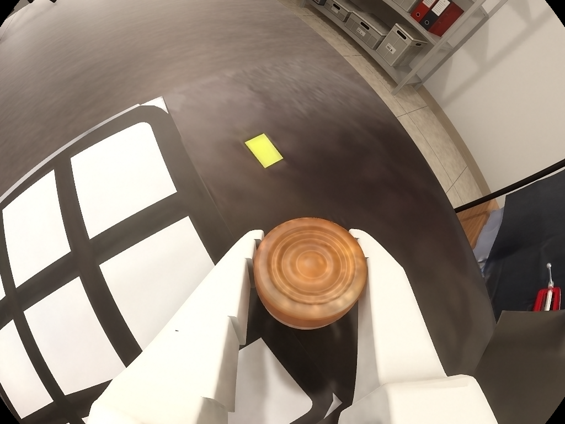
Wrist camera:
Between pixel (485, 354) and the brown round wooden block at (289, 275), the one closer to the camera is the brown round wooden block at (289, 275).
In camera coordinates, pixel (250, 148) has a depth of 0.118 m.
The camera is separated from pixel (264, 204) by 0.112 m.
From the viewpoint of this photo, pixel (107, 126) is 0.099 m away.
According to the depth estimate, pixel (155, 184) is 0.100 m from the camera.
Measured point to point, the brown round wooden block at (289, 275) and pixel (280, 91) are 0.121 m apart.
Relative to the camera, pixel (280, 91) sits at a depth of 0.137 m.
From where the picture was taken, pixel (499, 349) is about 0.114 m away.
